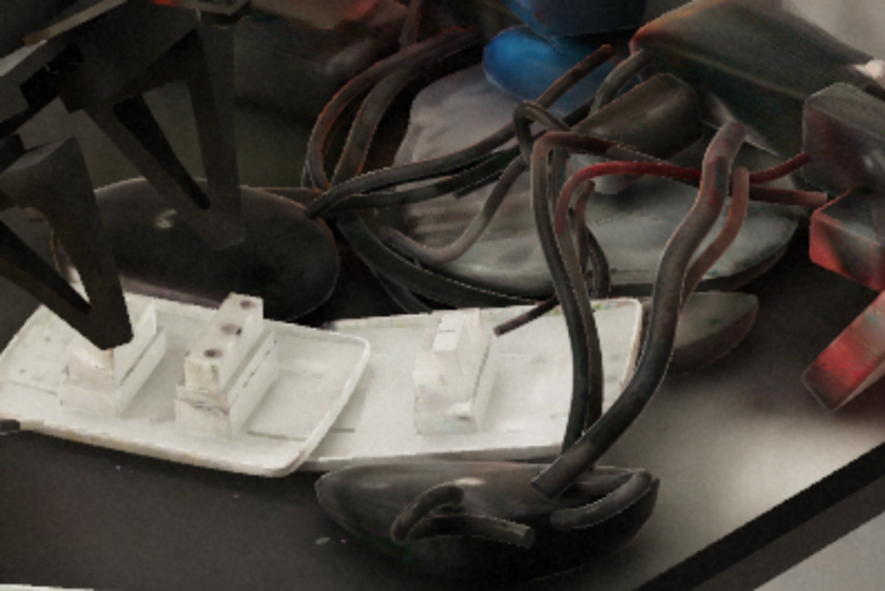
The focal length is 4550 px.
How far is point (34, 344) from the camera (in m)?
1.567
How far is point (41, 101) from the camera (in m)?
1.509
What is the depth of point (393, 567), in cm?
147.8
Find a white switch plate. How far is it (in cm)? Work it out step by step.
Position in the image: (201, 369)
Endpoints: (12, 339), (342, 405)
Apparent size = √((342 - 12)² + (405 - 339)²) = 337 px
True size ≈ 12.1 cm
Distance = focal length · true size / apparent size = 4550 · 12.1 / 337 = 163.4 cm
